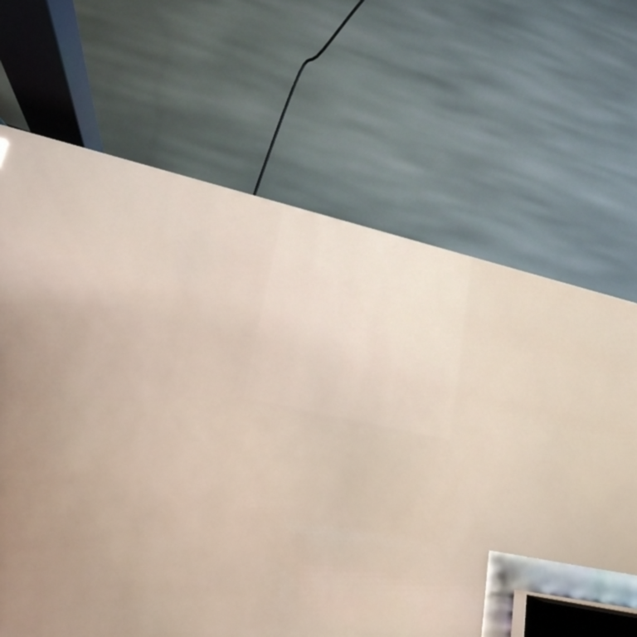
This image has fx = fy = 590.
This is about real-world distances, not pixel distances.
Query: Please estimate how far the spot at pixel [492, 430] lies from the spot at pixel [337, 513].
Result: 12.2cm
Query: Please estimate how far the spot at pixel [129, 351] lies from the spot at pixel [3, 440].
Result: 8.3cm
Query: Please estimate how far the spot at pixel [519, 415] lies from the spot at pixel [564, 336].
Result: 7.1cm
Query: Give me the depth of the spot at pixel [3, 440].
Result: 32.7cm
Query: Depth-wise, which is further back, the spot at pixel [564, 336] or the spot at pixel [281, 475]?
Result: the spot at pixel [564, 336]
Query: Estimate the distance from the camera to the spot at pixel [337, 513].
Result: 36.4cm
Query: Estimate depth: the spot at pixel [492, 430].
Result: 40.1cm
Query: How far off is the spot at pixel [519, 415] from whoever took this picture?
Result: 40.9cm
